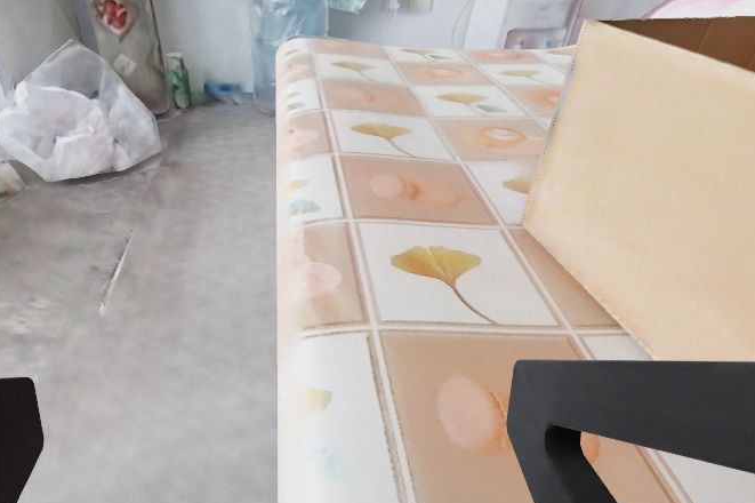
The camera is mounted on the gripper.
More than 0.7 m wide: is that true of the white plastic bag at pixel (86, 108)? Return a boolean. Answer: False
